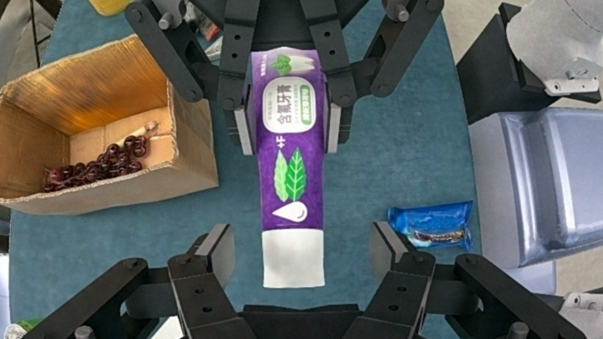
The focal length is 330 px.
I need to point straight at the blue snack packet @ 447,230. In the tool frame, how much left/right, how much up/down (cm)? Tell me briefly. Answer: Move 16.8 cm to the right and 7.5 cm down.
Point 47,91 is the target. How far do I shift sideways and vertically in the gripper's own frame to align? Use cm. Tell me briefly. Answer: It's 29.4 cm to the left and 9.1 cm up.
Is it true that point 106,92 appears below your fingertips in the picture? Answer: No.
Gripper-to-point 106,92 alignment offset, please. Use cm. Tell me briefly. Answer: I'd say 23.2 cm to the left and 8.6 cm up.
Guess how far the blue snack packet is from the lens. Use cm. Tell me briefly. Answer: Estimated at 34.8 cm.
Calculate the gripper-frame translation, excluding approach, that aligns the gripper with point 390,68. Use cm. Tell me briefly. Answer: Approximately 4.0 cm to the right and 8.1 cm up.
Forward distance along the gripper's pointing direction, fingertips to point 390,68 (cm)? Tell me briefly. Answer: Still 0.6 cm.
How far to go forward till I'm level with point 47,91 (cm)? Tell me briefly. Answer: Around 16.2 cm to go.
